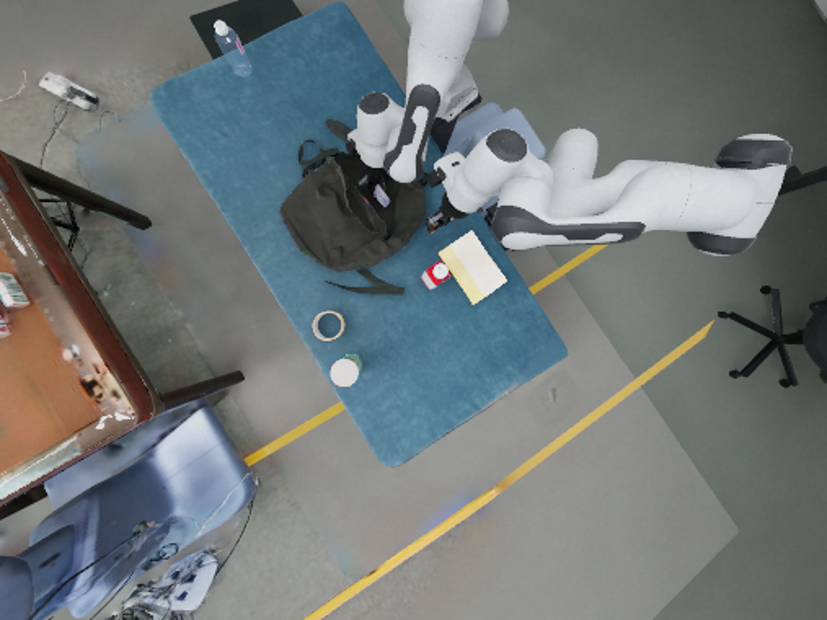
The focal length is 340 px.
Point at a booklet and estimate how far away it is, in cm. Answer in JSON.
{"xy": [470, 255], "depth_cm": 115.2}
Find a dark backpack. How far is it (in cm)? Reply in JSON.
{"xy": [344, 225], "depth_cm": 108.2}
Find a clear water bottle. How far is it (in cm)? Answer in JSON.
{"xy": [234, 43], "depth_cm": 97.5}
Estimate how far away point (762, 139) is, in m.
0.584
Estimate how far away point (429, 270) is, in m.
0.977
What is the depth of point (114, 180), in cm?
174.5
